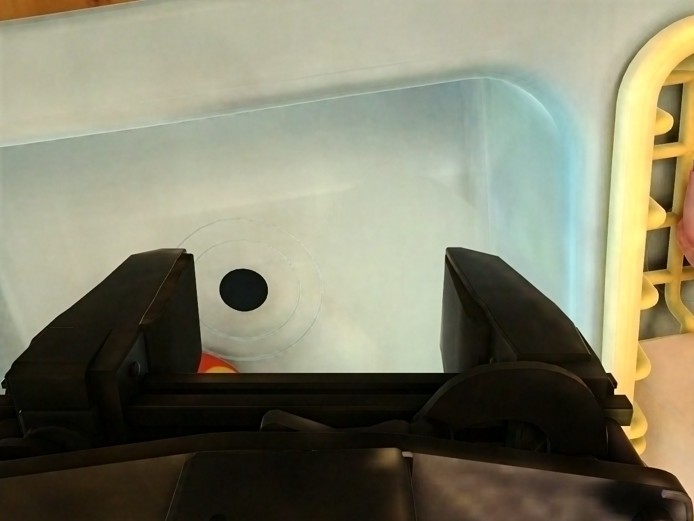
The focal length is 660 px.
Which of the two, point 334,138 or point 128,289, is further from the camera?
point 334,138

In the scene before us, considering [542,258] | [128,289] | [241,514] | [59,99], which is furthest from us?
[542,258]

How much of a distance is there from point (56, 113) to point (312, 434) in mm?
118

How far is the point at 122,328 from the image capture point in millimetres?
108

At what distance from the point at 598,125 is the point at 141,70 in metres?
0.118

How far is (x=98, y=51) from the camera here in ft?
0.514

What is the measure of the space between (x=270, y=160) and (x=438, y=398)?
0.152 meters

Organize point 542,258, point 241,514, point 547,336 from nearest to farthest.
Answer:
1. point 241,514
2. point 547,336
3. point 542,258

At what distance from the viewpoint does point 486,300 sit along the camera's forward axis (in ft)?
0.373

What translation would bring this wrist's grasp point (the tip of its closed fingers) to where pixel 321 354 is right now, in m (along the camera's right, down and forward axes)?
(-0.005, 0.030, 0.117)

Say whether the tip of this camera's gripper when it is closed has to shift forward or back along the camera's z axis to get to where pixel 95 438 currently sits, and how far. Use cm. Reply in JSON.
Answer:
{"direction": "back", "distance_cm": 4.8}

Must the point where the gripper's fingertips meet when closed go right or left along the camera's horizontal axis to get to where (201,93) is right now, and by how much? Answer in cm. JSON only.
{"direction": "left", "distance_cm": 3.0}

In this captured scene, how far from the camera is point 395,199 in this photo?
0.238 m

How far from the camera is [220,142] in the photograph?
0.224m

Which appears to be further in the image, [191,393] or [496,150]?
[496,150]

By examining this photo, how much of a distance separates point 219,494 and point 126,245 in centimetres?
17.7

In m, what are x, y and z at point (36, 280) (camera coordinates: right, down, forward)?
(-0.112, 0.007, 0.239)

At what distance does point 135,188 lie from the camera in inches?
8.98

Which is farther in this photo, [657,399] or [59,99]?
[657,399]

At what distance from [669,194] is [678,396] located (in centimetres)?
7.6

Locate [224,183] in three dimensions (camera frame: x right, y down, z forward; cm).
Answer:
(-4.3, -2.7, 23.0)

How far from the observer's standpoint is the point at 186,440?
0.278 ft

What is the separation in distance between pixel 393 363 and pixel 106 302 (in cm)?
16.6

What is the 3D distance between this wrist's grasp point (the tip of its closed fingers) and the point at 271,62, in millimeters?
59

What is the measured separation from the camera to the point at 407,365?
26.8cm

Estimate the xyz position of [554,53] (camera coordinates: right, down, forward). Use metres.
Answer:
(0.052, -0.052, 0.166)

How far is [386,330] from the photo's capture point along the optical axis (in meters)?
0.260
